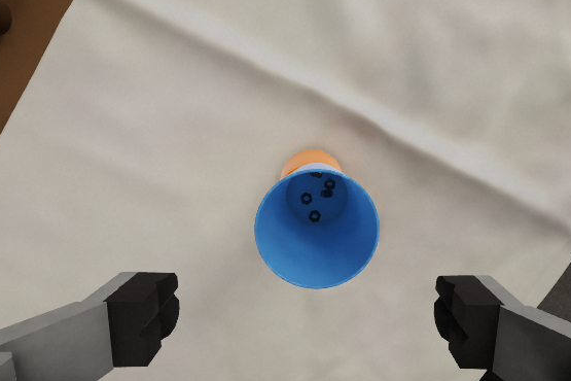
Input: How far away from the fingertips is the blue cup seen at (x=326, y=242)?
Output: ~4.2 in.
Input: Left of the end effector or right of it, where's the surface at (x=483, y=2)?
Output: Right.
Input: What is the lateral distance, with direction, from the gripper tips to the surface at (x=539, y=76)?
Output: 8.7 in to the right.
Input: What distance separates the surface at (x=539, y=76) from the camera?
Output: ~11.3 in.
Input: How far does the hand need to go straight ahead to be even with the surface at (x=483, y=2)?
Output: ~8.4 in.
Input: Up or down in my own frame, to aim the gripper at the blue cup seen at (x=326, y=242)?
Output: Down.
